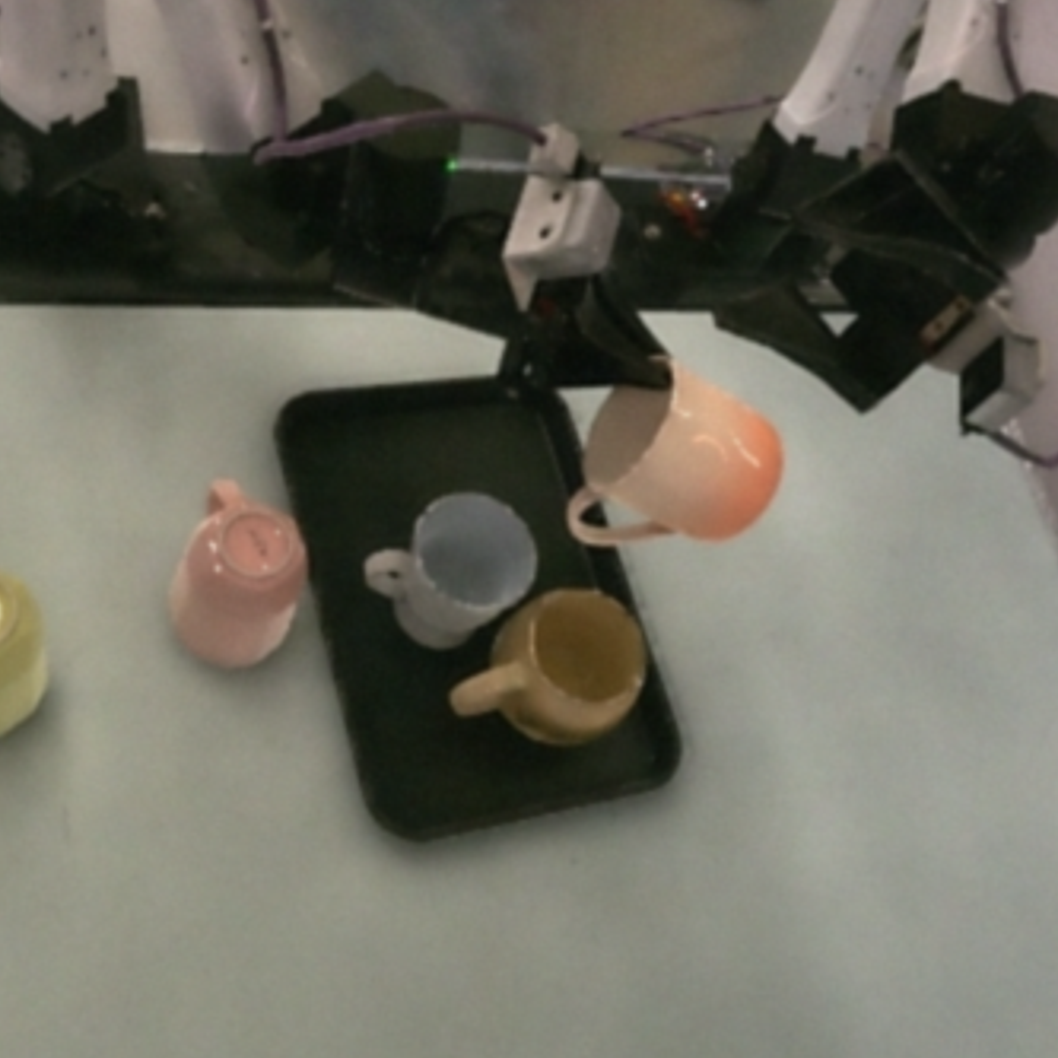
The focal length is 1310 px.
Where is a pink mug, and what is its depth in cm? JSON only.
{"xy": [239, 595], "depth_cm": 80.9}
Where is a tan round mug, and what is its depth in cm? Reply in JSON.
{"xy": [583, 687], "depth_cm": 95.3}
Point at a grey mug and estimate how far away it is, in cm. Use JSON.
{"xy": [494, 544], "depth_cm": 91.9}
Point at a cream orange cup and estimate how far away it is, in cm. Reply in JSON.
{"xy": [659, 452], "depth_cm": 73.2}
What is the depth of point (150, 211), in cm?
100.6
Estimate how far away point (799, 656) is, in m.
1.034
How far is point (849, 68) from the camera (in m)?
1.012
